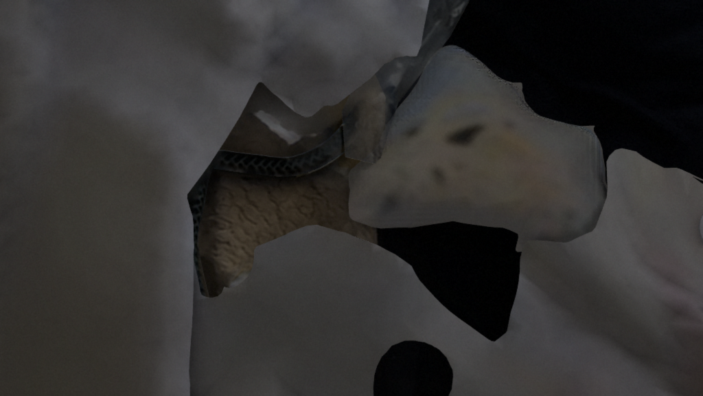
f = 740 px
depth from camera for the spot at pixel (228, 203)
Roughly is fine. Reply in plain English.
The estimated depth of the spot at pixel (228, 203) from the camera is 0.53m.
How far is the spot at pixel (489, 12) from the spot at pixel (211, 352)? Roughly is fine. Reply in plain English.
The spot at pixel (489, 12) and the spot at pixel (211, 352) are 0.39m apart.
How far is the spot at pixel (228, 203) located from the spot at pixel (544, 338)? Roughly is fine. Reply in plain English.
The 3D distance between the spot at pixel (228, 203) and the spot at pixel (544, 338) comes to 0.23m.
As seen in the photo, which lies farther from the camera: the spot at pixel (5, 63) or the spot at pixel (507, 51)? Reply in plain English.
Between the spot at pixel (5, 63) and the spot at pixel (507, 51), the object deeper in the scene is the spot at pixel (507, 51).
